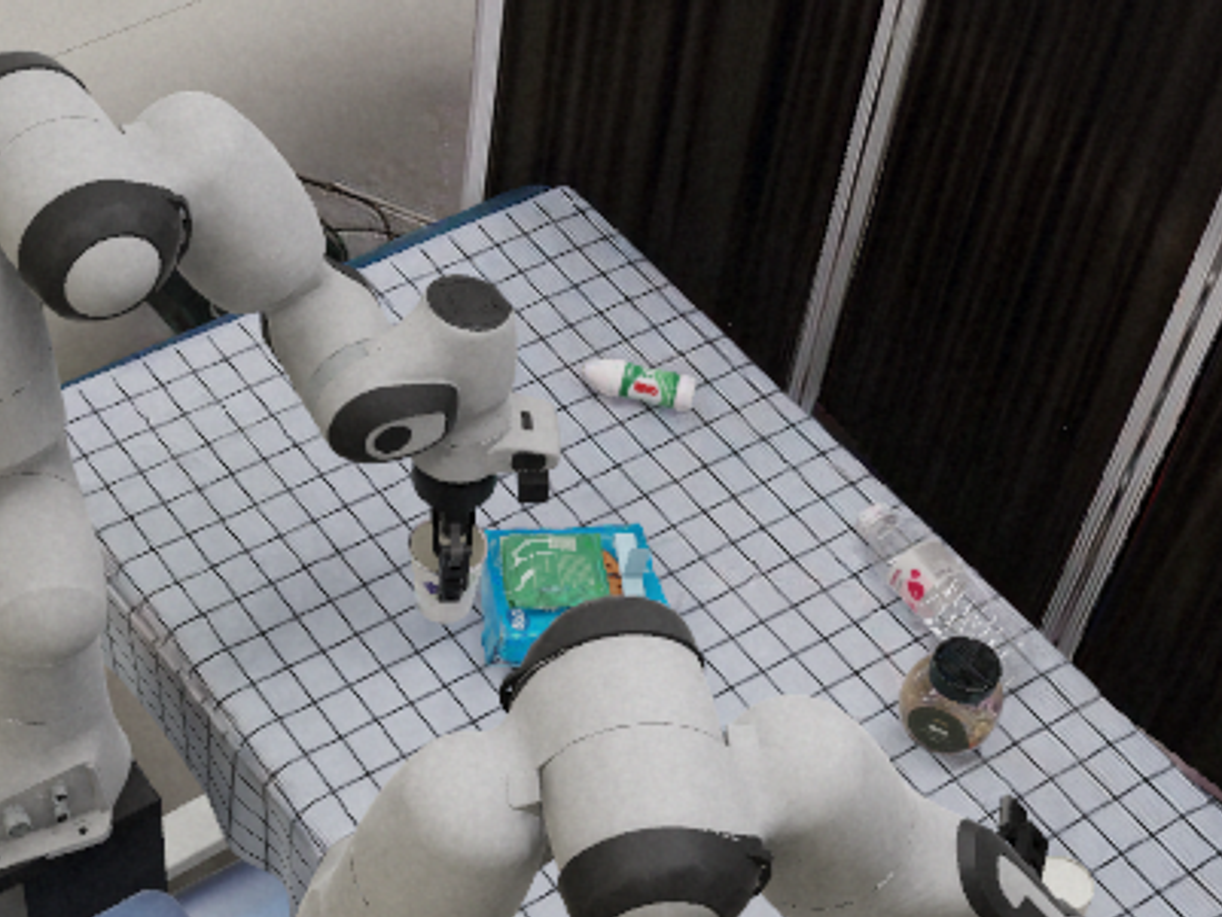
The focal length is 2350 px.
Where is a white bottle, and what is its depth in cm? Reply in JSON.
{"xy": [656, 394], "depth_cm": 240.4}
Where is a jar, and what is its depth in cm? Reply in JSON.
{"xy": [949, 735], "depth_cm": 213.5}
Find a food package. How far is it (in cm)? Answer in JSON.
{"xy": [556, 555], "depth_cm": 221.4}
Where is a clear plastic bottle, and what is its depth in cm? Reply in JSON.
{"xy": [927, 568], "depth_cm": 222.9}
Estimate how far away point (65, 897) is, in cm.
212.2
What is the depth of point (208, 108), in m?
1.614
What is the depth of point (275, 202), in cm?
165.1
